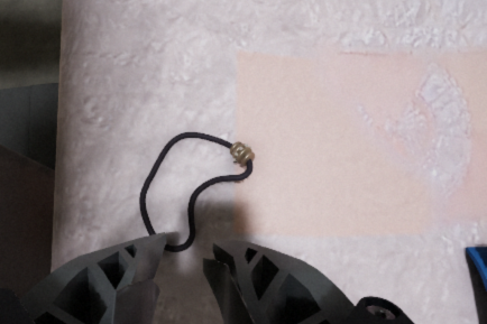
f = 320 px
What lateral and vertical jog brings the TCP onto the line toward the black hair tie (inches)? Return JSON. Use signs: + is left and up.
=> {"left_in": -1.0, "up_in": 1.1}
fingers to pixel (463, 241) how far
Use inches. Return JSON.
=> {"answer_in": 5.9}
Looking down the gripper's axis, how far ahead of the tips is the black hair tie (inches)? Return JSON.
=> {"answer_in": 2.0}
